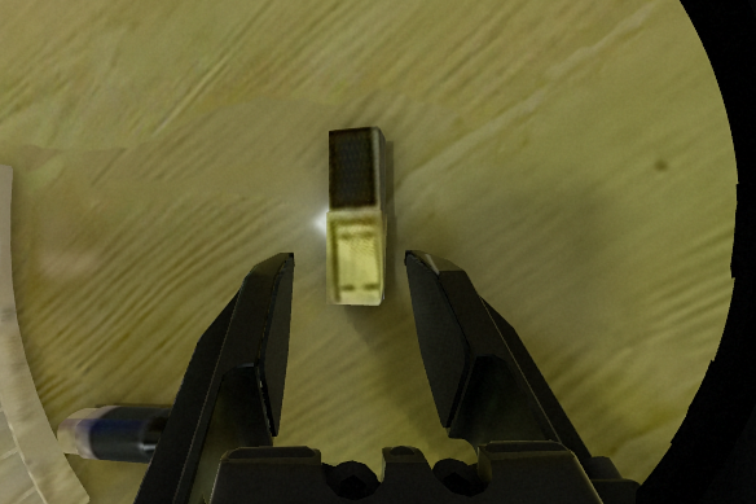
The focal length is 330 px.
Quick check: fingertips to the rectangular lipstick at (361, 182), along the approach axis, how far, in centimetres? approximately 2.7cm
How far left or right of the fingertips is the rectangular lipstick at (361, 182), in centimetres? 0.5cm to the right
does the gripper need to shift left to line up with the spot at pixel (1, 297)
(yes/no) yes
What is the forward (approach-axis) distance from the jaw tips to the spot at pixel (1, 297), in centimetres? approximately 5.4cm
